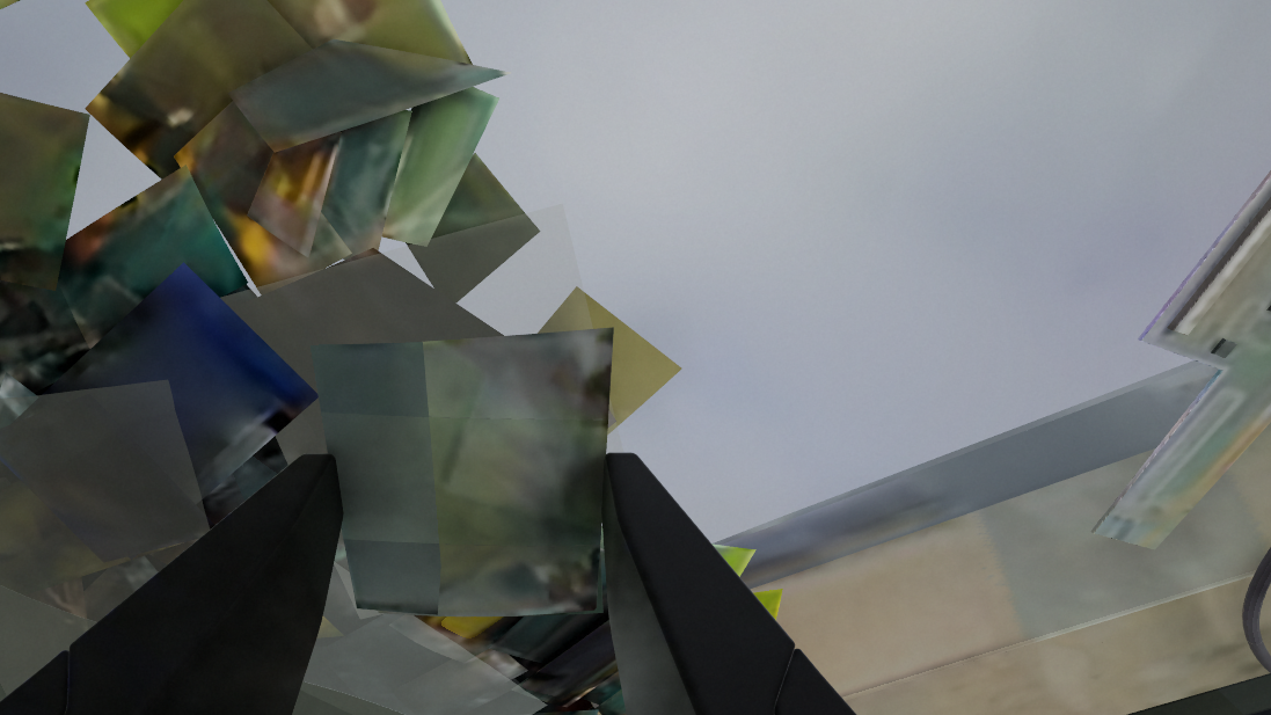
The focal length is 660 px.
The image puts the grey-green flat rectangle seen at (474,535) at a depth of 9 cm.
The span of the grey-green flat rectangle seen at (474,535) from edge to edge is 4 cm.
